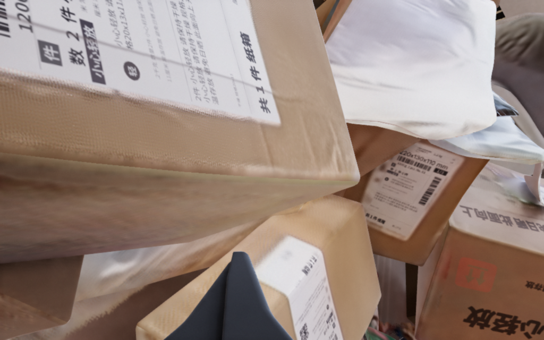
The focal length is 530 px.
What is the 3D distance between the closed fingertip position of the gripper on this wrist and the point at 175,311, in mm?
214

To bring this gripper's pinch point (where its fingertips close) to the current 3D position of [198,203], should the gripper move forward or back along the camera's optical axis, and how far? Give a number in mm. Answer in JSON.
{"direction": "forward", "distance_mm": 51}

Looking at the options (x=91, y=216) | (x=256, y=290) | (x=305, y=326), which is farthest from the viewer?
(x=305, y=326)

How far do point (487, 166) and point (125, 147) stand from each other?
29.27 inches

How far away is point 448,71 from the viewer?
0.526 m

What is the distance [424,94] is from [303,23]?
290 mm

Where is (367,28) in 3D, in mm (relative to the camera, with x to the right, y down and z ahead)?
(106, -157, 584)

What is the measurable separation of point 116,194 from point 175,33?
0.049 metres

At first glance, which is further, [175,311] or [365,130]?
[365,130]

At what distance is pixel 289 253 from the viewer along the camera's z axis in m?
0.419

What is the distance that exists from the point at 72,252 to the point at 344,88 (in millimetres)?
350

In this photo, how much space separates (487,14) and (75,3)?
1.894 feet

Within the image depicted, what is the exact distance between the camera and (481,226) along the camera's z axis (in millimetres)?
623

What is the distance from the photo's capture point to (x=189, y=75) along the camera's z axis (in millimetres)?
149

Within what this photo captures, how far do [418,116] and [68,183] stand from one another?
0.372m

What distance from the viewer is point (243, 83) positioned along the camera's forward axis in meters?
0.172

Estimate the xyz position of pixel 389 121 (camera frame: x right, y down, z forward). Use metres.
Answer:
(0.102, -0.042, 0.455)

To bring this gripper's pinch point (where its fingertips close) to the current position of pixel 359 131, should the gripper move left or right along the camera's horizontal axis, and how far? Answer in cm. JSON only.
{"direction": "right", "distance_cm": 10.0}

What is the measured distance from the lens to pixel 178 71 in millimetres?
145

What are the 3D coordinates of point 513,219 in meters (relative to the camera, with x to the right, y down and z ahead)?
(0.295, 0.061, 0.642)

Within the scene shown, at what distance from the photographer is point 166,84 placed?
13.9cm

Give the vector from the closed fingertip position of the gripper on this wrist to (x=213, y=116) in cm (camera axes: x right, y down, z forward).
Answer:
(-0.9, -4.1, 2.7)

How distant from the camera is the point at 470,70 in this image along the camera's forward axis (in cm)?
51.9

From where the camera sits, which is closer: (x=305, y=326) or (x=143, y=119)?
(x=143, y=119)

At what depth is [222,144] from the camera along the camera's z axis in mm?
151

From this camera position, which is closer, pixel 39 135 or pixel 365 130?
pixel 39 135

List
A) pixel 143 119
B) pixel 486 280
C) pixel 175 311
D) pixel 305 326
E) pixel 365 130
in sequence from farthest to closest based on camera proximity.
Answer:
pixel 486 280 > pixel 365 130 > pixel 305 326 > pixel 175 311 > pixel 143 119
